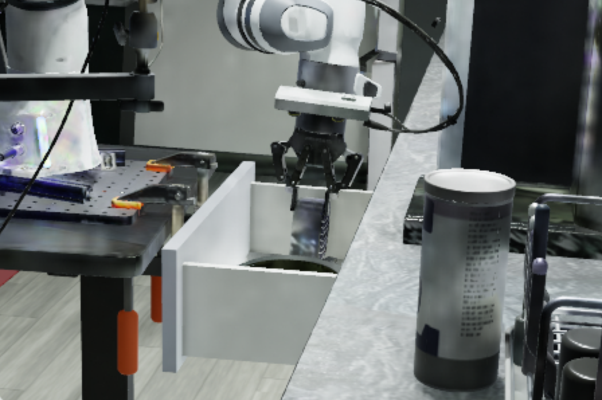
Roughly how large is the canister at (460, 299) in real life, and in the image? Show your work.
True size ≈ 16.7 cm
Edge pixels: (454, 391), (468, 202)
Size in pixels = √((468 - 454)² + (391 - 202)²) = 190 px
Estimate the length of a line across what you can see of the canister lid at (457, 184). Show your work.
True size ≈ 7.7 cm
Edge pixels: (423, 182), (515, 189)
Size in pixels = √((515 - 423)² + (189 - 182)²) = 92 px
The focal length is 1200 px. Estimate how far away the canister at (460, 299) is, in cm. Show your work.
Depth = focal length · true size / size in pixels = 1200 · 16.7 / 190 = 105.5 cm
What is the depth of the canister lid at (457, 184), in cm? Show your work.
Depth = focal length · true size / size in pixels = 1200 · 7.7 / 92 = 100.4 cm
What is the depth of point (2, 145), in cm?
168.2
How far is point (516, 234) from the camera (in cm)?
140.8
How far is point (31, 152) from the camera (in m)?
1.679
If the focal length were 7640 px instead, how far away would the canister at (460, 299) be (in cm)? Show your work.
Depth = focal length · true size / size in pixels = 7640 · 16.7 / 190 = 671.5 cm
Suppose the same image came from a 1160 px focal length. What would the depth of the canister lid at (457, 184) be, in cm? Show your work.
Depth = focal length · true size / size in pixels = 1160 · 7.7 / 92 = 97.1 cm
